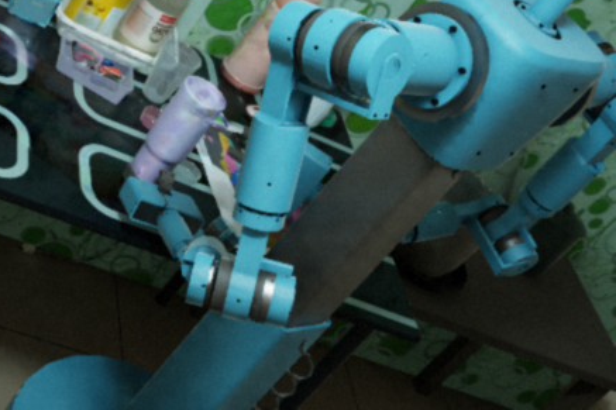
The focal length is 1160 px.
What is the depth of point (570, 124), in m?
3.10
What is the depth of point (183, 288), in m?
3.31
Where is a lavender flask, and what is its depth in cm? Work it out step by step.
Location: (189, 128)
Edges: (151, 128), (188, 156)
Apparent size = √((188 - 151)² + (156 - 128)²) = 46 px
True size ≈ 8.7 cm
Depth = focal length · true size / apparent size = 1160 · 8.7 / 46 = 219.4 cm
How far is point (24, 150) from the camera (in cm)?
213.9
